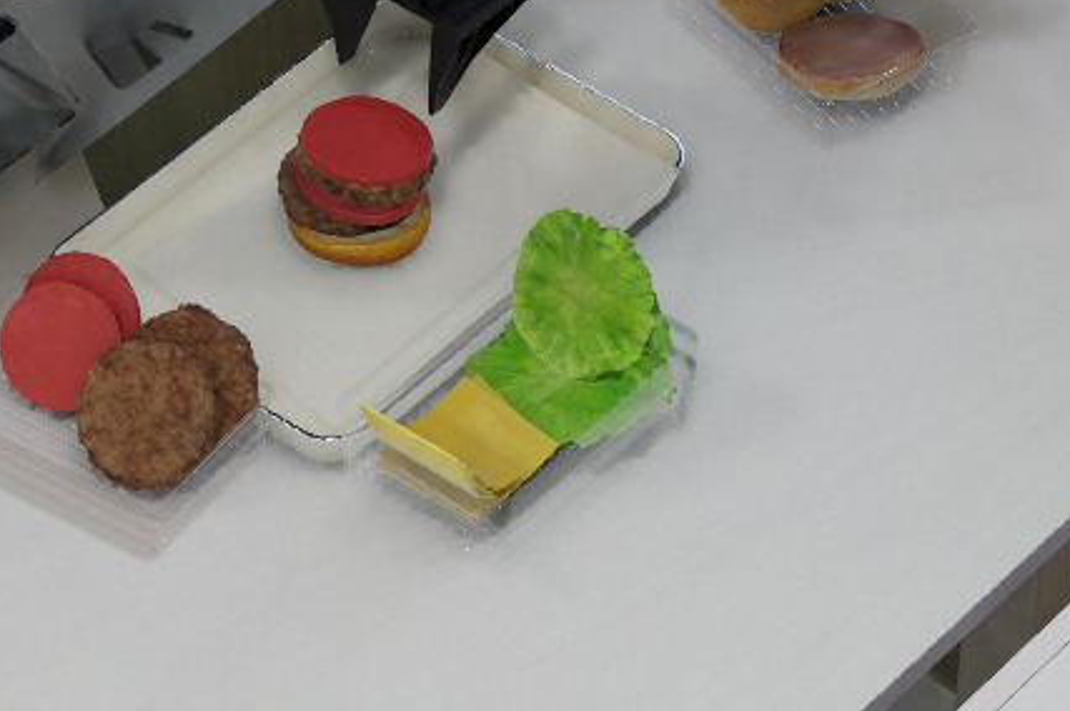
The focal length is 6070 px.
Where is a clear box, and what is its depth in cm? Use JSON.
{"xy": [48, 479], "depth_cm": 369.4}
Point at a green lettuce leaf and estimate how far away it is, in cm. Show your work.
Location: (580, 296)
Edges: (551, 368), (613, 227)
Span in pixels = sqrt((613 - 551)**2 + (368 - 227)**2) = 154 px
Real span ~ 10.0 cm
Distance = focal length * real span / span in pixels = 6070 * 10.0 / 154 = 394.2 cm
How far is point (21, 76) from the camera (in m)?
4.320
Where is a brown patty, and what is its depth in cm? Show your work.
Location: (171, 421)
Edges: (145, 333), (145, 490)
Span in pixels = 490 - 333 = 157 px
Real span ~ 9.7 cm
Distance = focal length * real span / span in pixels = 6070 * 9.7 / 157 = 375.0 cm
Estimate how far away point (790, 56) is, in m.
4.023
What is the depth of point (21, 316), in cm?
378.2
